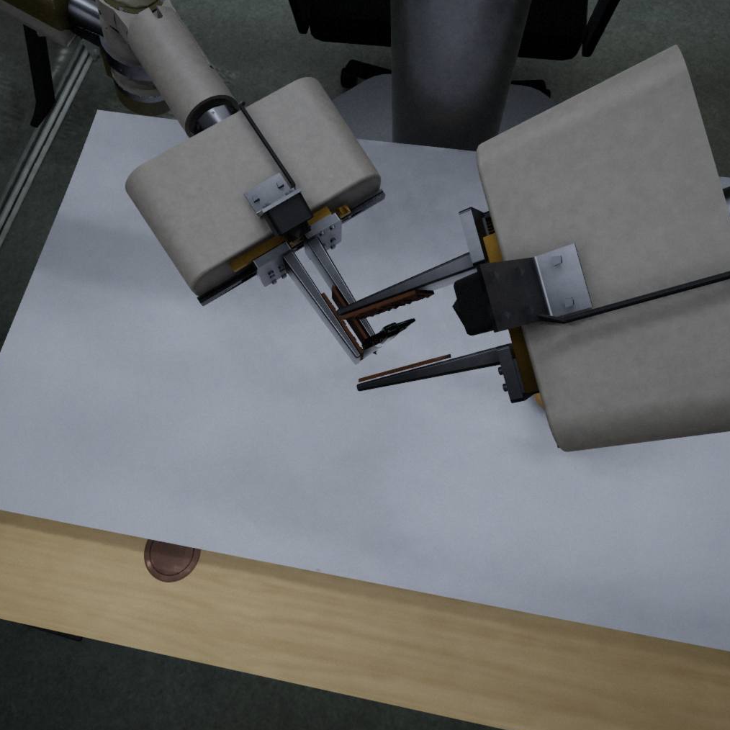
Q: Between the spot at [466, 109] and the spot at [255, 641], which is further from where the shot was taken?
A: The spot at [466, 109].
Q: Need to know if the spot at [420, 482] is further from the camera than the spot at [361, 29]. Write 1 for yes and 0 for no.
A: 0
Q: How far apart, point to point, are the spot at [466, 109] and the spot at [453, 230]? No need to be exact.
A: Approx. 17 centimetres.
